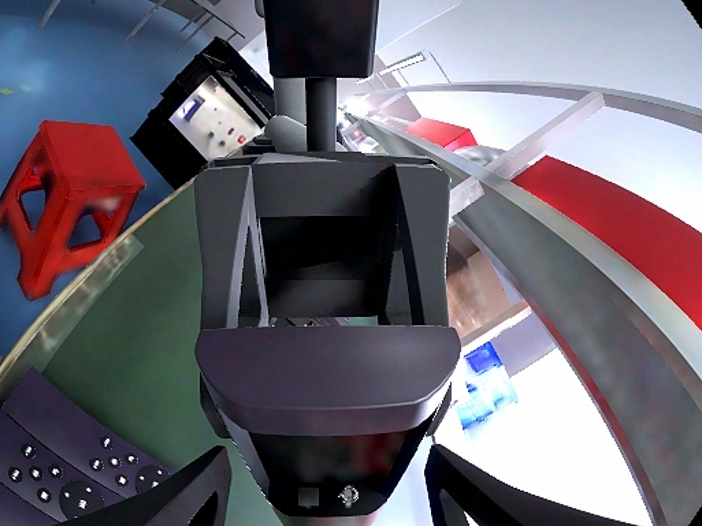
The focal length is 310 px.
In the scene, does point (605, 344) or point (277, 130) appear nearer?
point (277, 130)

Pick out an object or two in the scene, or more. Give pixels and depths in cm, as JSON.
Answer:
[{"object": "red stool", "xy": [92, 186], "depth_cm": 62.7}, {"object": "dark purple remote housing", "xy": [88, 436], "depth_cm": 13.4}]

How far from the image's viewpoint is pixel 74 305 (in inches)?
7.52

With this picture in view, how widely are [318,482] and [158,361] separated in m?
0.248

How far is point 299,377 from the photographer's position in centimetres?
3.9

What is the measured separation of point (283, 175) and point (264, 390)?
0.080 metres

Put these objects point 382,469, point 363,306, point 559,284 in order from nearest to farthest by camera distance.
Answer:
point 382,469
point 363,306
point 559,284

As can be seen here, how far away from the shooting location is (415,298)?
7.1 centimetres

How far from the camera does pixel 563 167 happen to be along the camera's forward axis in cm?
58.3

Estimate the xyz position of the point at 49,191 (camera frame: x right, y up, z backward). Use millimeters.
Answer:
(-837, 209, -551)

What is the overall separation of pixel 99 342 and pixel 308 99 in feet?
0.844

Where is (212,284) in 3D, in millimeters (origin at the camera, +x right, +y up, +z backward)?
(-31, -5, -65)

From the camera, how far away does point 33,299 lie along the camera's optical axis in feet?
2.081

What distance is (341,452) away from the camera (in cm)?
6.5

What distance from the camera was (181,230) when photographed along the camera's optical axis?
39.1 cm

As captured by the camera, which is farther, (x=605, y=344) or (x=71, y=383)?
(x=605, y=344)

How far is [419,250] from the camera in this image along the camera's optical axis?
0.075 meters

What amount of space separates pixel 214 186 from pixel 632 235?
57.3 cm
